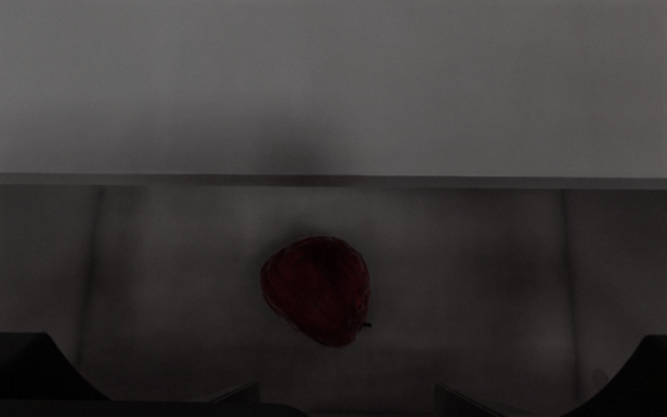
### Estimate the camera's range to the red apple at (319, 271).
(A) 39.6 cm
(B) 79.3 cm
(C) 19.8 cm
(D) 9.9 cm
C

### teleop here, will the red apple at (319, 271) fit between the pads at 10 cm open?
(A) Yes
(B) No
A

